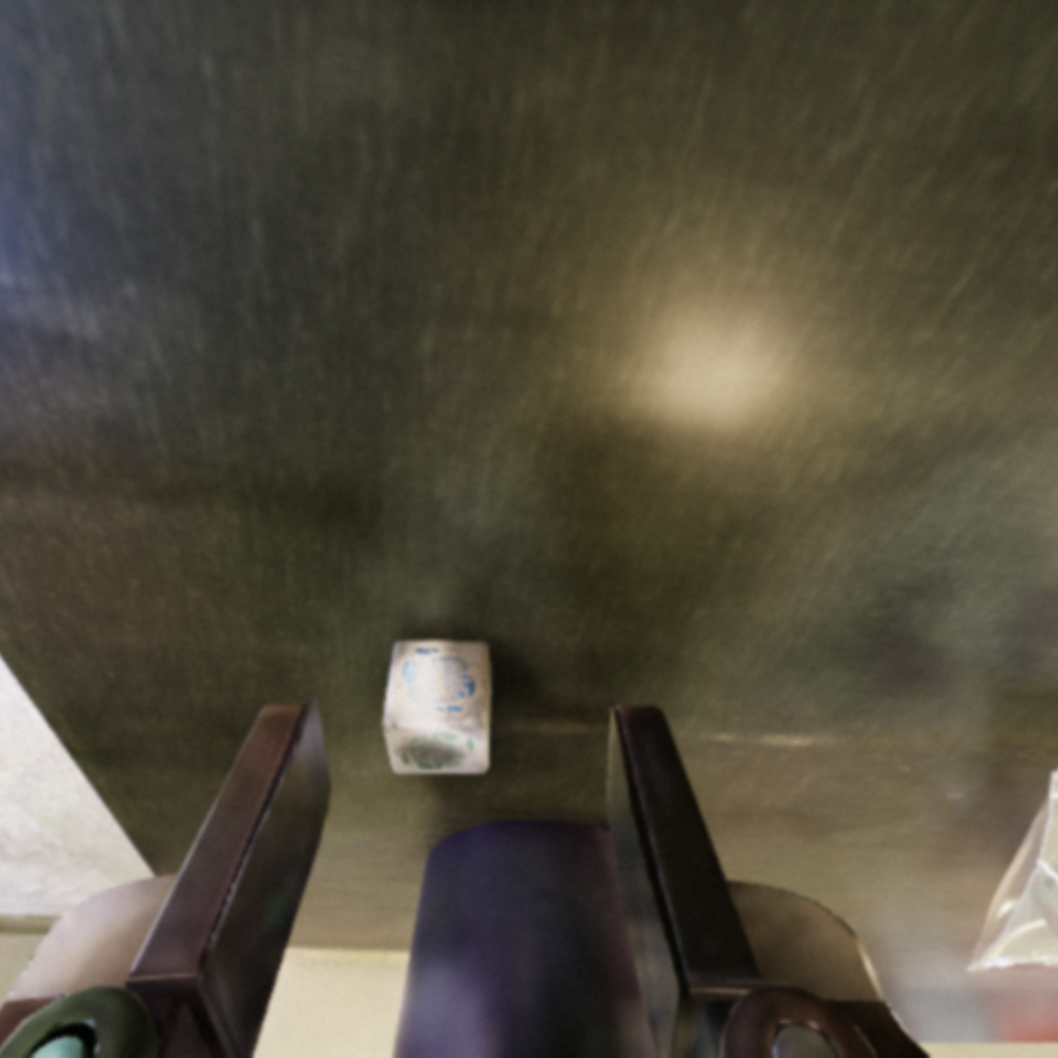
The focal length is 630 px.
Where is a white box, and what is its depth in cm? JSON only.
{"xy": [455, 726], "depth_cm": 9.5}
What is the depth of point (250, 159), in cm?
6.0
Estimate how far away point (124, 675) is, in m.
0.114
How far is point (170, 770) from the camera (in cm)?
13.7
